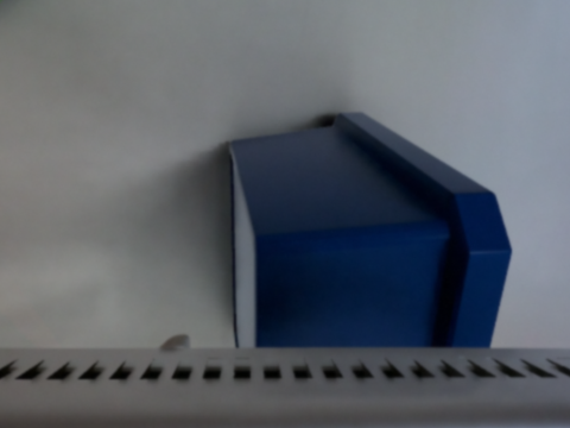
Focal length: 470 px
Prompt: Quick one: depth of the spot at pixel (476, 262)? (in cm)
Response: 10.5cm

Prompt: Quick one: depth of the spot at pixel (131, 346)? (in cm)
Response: 21.0cm

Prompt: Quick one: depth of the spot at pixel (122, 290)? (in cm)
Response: 19.8cm

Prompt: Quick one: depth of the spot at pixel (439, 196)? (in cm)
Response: 11.3cm

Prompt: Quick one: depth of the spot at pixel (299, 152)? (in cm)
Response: 16.5cm

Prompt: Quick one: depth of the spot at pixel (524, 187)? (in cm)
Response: 26.4cm

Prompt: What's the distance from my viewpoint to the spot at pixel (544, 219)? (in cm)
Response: 28.0cm

